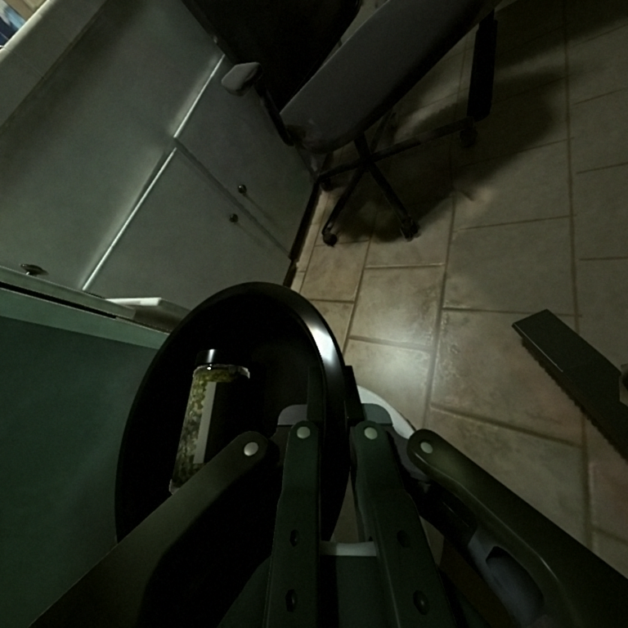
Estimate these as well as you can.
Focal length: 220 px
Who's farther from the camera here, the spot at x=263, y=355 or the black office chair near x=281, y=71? Farther: the black office chair near x=281, y=71
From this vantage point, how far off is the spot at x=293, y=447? Its depth is about 0.074 metres.
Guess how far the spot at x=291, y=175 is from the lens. Estimated at 1.052 metres.
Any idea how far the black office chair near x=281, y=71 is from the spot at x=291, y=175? My estimate is 0.347 metres.
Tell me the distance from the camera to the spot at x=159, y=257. It's about 0.635 metres away.
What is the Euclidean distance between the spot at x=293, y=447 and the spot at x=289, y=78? About 1.114 metres, straight-line.
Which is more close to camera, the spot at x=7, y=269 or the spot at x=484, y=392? The spot at x=7, y=269, by the look of it.
